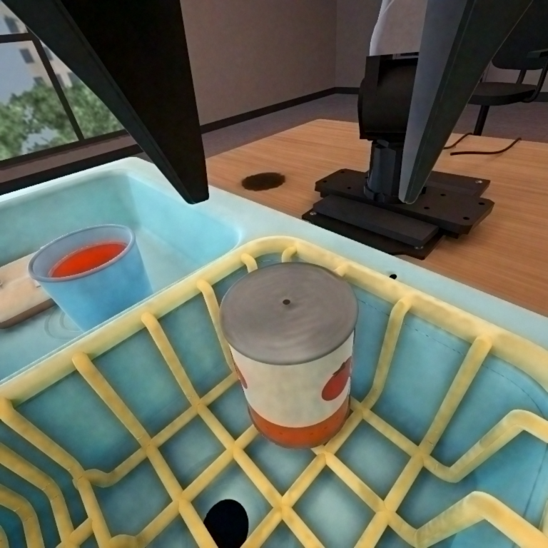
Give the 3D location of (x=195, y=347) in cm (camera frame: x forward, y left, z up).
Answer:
(14.5, 3.7, -3.5)

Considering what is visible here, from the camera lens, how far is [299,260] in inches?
5.67

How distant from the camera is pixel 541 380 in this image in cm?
8.4

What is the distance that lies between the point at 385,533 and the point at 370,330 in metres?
0.069

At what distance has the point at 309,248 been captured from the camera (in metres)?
0.139

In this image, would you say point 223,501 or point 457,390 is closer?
point 457,390

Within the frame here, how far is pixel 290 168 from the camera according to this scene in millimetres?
544

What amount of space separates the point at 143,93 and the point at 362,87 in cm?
28.2

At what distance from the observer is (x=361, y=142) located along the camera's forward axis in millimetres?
623

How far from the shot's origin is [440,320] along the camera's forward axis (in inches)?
4.03

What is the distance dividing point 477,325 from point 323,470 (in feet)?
0.263

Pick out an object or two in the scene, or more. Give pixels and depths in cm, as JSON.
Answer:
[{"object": "light blue cup", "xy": [105, 299], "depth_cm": 14.5}, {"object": "yellow dish rack", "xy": [153, 310], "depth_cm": 11.9}]

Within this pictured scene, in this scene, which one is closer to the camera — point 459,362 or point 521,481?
point 521,481

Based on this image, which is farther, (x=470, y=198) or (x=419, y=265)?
(x=470, y=198)

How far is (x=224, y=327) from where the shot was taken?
96mm

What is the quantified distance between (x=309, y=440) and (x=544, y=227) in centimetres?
36.5

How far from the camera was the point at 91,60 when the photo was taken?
6.3cm

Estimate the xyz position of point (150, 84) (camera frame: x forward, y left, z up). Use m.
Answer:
(0.078, 0.032, 0.048)
